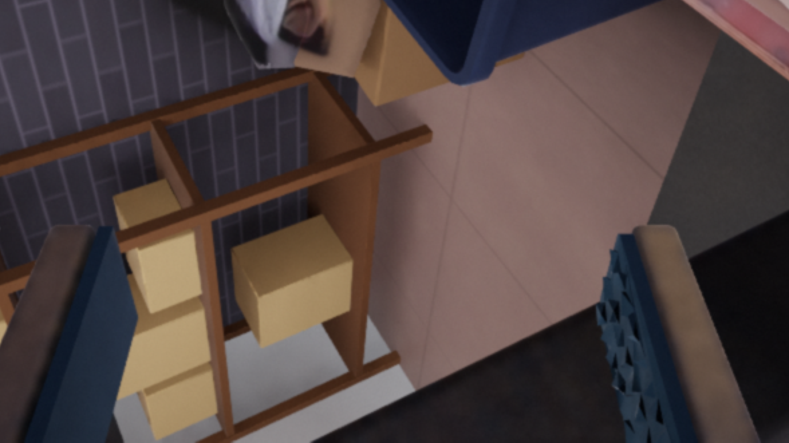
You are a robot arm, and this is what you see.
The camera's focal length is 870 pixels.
- In a straight line, how far is the spot at pixel 352,438 from the fingertips? Roughly is fine. Spell it out.
- Seventeen inches
